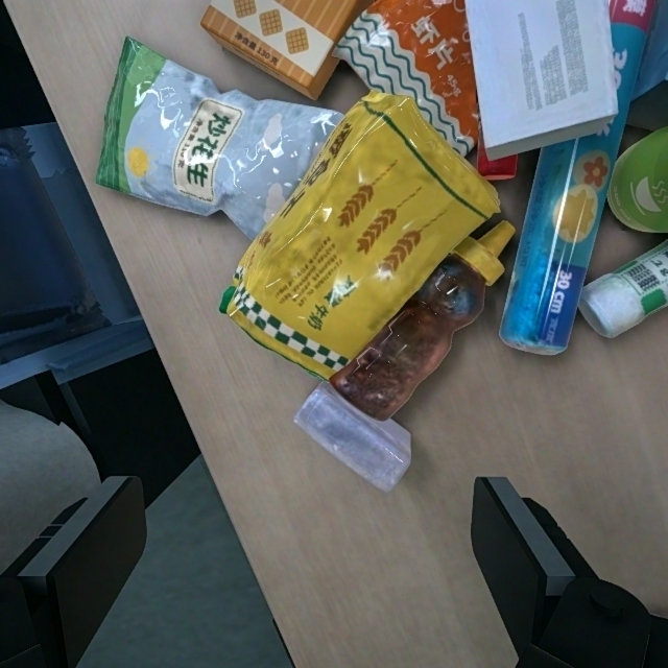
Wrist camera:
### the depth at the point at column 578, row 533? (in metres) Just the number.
0.365

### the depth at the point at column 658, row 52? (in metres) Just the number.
0.261

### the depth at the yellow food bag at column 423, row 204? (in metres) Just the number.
0.263

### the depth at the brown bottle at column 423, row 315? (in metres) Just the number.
0.301

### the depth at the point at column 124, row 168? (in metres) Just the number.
0.339

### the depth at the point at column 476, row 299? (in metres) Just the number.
0.300

